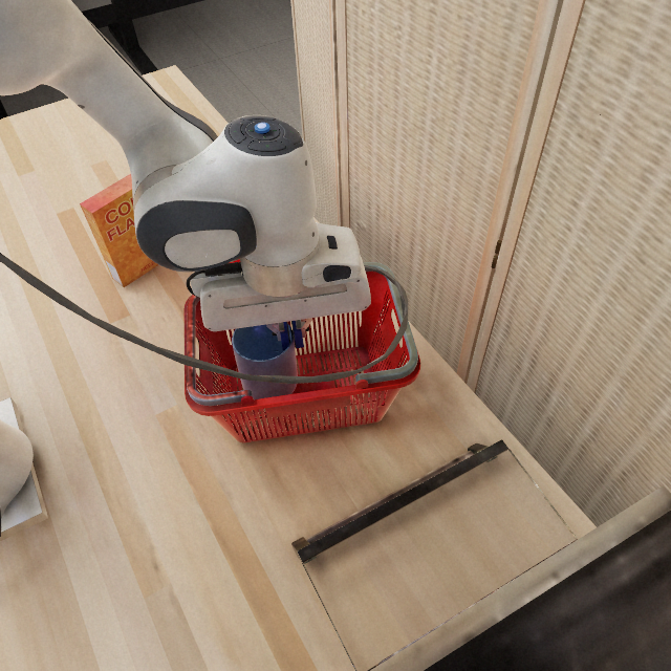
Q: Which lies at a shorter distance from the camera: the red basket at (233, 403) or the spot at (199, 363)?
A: spot at (199, 363)
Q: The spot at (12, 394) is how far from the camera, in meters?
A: 0.905
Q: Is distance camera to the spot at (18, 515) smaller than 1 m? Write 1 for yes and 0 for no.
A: 1
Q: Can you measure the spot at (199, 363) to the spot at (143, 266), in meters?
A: 0.589
